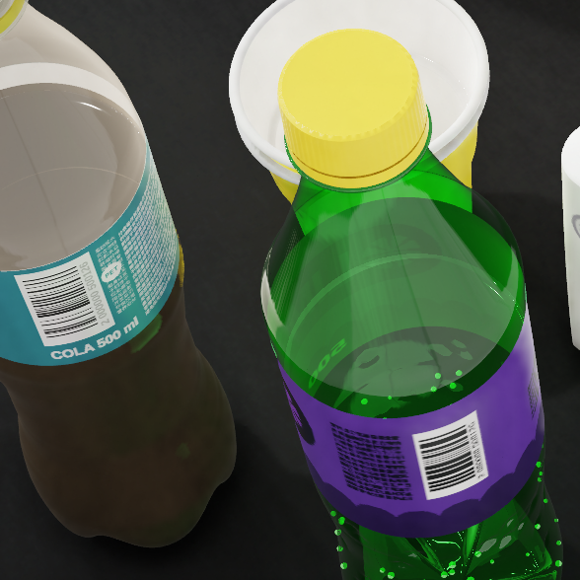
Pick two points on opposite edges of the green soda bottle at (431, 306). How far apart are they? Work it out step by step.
Physical size ≈ 6.0 cm
Opposite edges: (267, 330), (525, 293)
Size in the image = √((525 − 267)² + (330 − 293)²) = 261 px
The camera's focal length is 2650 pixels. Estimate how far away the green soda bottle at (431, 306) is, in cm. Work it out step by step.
Distance from the camera = focal length × physical size ÷ size in the image = 2650 × 6.0 ÷ 261 = 60.9 cm
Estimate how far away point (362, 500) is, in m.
0.650
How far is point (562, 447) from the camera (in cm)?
78.2
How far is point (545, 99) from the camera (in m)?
0.855
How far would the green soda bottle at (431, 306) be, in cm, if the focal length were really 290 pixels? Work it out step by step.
Distance from the camera = focal length × physical size ÷ size in the image = 290 × 6.0 ÷ 261 = 6.7 cm
